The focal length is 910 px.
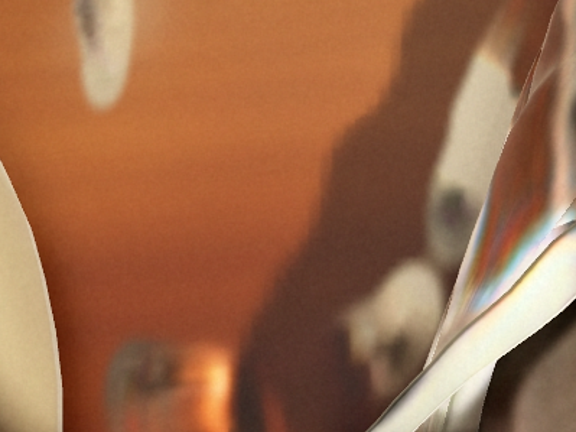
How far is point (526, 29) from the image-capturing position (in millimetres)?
202

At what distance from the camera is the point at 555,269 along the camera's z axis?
112 millimetres

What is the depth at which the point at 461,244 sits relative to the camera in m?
0.169

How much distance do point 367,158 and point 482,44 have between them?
0.041 m

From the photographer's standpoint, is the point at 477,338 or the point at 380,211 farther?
the point at 380,211

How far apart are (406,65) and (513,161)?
0.230 ft

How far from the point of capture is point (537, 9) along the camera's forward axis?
0.205 meters

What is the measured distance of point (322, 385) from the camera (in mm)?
155

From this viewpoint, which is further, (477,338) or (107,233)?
(107,233)

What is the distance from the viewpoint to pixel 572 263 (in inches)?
4.39

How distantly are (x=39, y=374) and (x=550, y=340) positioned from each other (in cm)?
8.2

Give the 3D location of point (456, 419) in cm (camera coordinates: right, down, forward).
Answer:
(2.2, 2.7, 11.6)

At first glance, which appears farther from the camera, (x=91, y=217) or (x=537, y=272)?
(x=91, y=217)

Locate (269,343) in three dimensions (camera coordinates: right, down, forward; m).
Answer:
(-0.003, 0.023, 0.161)

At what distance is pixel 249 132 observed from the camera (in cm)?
19.4

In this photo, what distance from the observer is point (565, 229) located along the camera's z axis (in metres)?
0.115

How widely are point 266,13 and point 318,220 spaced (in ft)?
0.205

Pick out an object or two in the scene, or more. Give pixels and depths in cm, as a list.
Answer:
- shoe [539,419]: 13.2 cm
